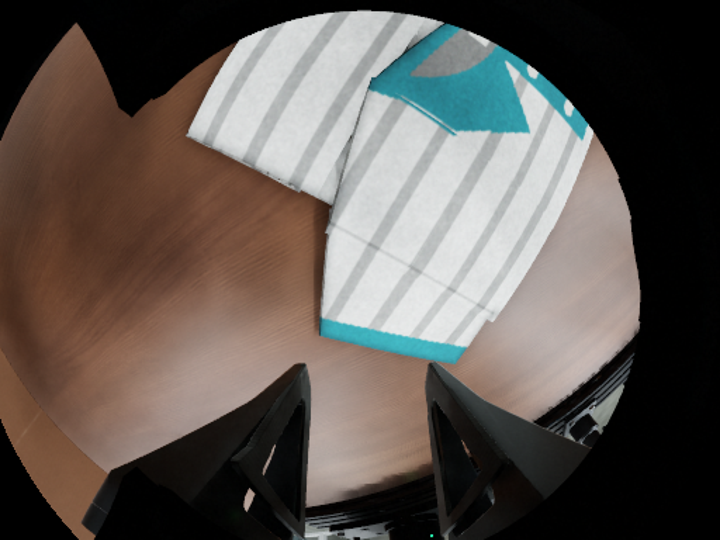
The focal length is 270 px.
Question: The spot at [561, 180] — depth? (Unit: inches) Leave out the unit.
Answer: 5.2

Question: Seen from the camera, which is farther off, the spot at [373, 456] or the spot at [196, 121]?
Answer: spot at [373, 456]

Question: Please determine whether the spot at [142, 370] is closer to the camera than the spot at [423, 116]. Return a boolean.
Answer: false

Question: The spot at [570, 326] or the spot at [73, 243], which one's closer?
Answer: spot at [73, 243]

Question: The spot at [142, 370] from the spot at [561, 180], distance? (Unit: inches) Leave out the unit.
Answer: 13.6

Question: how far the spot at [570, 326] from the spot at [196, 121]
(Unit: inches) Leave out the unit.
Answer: 12.3

